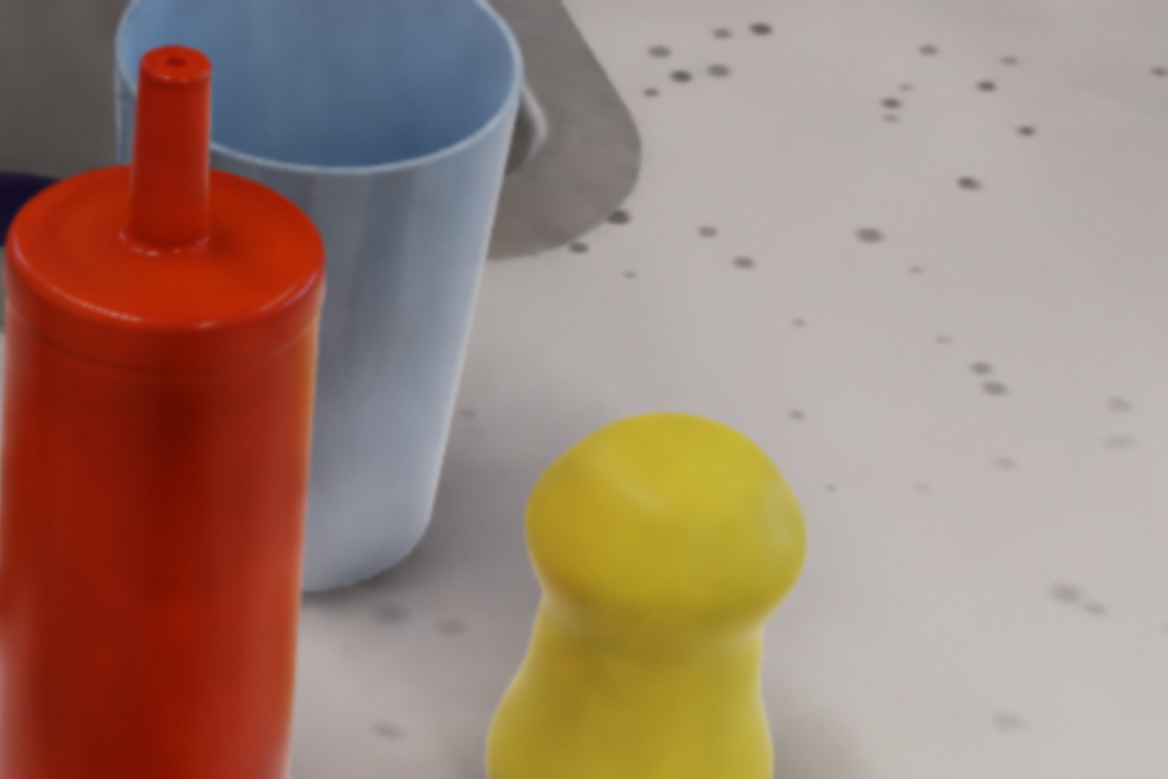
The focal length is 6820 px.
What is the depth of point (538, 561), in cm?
77.8
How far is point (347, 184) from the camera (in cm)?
78.6
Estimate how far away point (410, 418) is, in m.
0.818
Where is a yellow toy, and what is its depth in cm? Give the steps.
Position in the image: (652, 731)
Edge pixels: (534, 623), (763, 658)
Apparent span = sqrt((763 - 534)^2 + (658 - 623)^2) = 232 px
Actual span ≈ 2.7 cm
Distance = focal length * actual span / apparent span = 6820 * 2.7 / 232 = 79.4 cm
